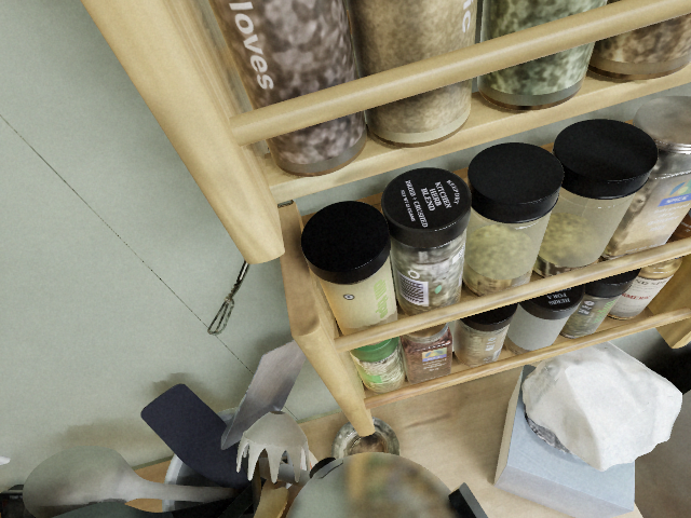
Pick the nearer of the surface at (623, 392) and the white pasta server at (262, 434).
white pasta server at (262, 434)
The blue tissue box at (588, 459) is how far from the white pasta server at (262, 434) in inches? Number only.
11.4
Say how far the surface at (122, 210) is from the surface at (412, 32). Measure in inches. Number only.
8.0
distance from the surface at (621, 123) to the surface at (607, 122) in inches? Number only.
0.3
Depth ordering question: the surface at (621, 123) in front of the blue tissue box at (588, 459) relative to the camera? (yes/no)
Yes
